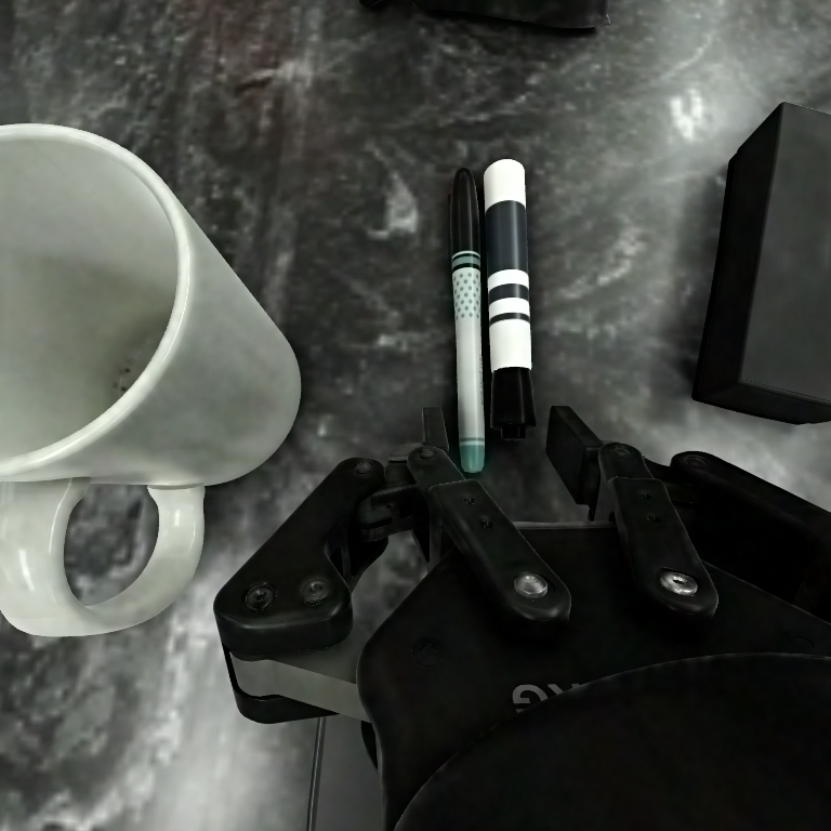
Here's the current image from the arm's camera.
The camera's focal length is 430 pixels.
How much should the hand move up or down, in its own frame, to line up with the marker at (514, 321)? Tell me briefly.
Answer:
The gripper should go 3.7 cm up.
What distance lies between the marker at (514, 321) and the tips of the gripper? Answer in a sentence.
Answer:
Distance from the claw tips to the marker at (514, 321) is estimated at 4.3 cm.
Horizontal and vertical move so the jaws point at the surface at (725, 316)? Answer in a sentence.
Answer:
In its own frame, the gripper should go toward the surface at (725, 316) by 9.6 cm to the right and 3.9 cm up.
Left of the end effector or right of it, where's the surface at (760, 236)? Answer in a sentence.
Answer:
In this image, the surface at (760, 236) sits on the gripper's right.
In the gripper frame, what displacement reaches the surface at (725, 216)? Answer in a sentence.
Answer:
It's 11.2 cm to the right, 7.7 cm up and 6.0 cm forward in the gripper's frame.
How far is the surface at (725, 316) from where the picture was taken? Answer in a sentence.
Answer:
Relative to the camera, the surface at (725, 316) sits at a depth of 17.7 cm.
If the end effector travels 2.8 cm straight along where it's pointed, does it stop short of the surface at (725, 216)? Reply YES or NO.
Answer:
YES.
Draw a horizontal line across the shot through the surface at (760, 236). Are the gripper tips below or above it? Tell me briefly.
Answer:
In the shot, the gripper tips are below the surface at (760, 236).
